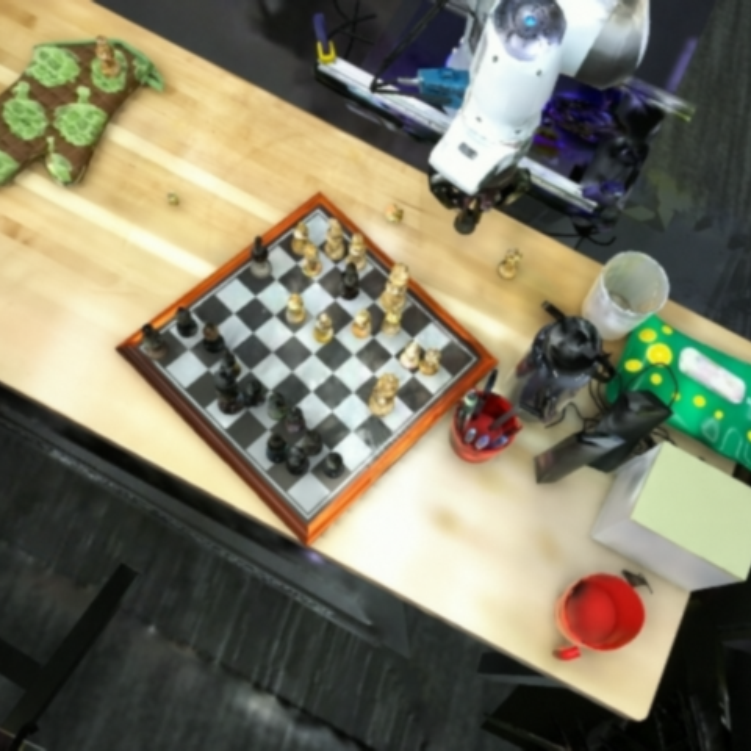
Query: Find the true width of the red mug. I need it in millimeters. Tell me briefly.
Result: Measured across, the red mug comes to 110 millimeters.
